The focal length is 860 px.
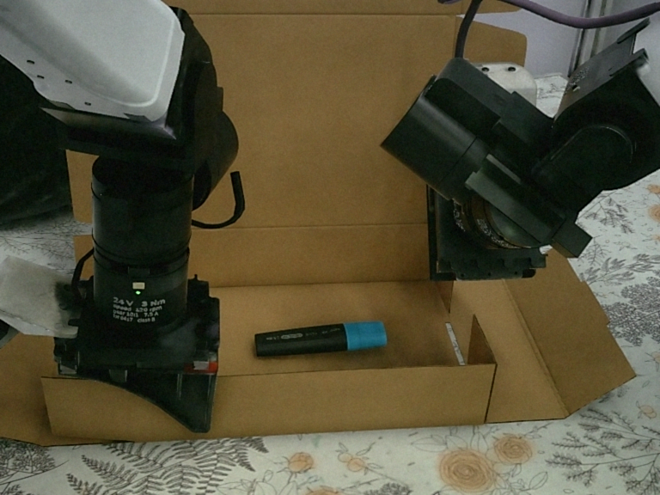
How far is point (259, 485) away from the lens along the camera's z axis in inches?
23.07

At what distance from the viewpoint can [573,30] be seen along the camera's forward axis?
1239 mm

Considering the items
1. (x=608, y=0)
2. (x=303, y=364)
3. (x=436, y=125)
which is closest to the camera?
(x=436, y=125)

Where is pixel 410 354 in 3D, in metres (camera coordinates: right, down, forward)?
(0.066, 0.087, 0.704)

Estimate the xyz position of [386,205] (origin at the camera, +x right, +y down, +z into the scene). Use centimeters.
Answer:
(4.9, -3.6, 74.7)

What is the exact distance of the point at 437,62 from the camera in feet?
2.268

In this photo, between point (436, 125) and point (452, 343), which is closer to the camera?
point (436, 125)

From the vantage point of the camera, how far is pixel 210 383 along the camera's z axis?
55.8cm

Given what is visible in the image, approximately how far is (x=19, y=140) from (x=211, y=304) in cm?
31.7

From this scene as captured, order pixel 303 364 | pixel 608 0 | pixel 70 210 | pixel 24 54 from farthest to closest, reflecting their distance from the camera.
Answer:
1. pixel 608 0
2. pixel 70 210
3. pixel 303 364
4. pixel 24 54

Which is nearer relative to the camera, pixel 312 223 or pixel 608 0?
pixel 312 223

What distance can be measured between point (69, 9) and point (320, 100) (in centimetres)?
38.4

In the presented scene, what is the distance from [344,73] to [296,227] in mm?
141

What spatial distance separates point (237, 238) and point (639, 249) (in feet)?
1.317

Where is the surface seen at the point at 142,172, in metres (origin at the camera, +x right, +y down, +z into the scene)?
(-0.104, -0.042, 0.476)

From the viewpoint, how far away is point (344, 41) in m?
0.675

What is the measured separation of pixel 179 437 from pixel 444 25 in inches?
14.71

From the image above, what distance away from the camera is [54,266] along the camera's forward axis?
787 millimetres

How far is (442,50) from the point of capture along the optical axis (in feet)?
2.254

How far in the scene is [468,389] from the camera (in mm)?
619

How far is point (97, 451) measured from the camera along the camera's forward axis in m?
0.605

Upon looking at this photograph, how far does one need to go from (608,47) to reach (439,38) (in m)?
0.203

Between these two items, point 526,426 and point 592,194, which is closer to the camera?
point 592,194
